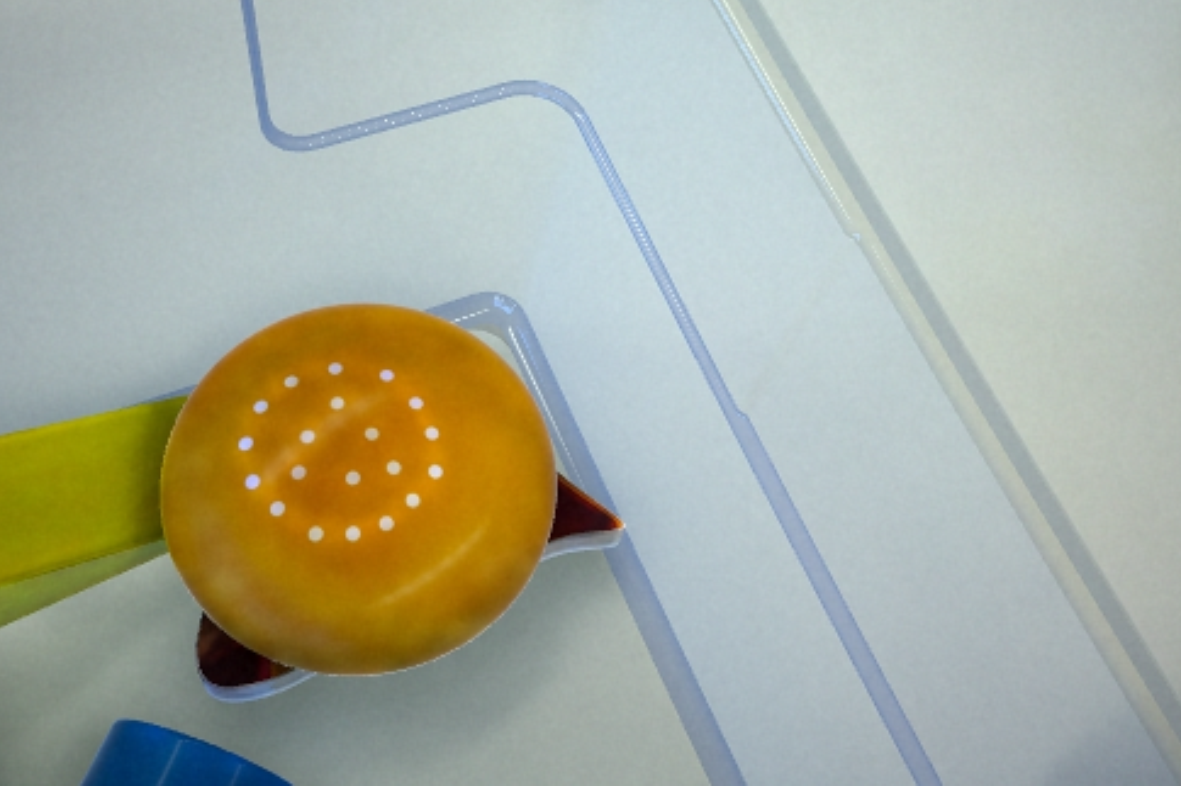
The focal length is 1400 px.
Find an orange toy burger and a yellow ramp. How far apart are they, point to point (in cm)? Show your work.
Orange toy burger: pixel (361, 553), depth ≈ 24.1 cm
Yellow ramp: pixel (28, 556), depth ≈ 24.1 cm
Offset across the image ≈ 5.7 cm
Depth offset = 24.1 − 24.1 = 0.0 cm
Straight-line distance = √(offset across the image² + depth offset²) = √(5.7² + 0.0²) = 5.7 cm
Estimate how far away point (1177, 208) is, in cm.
35.3
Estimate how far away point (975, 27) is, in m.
0.371
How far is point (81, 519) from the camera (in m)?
0.250
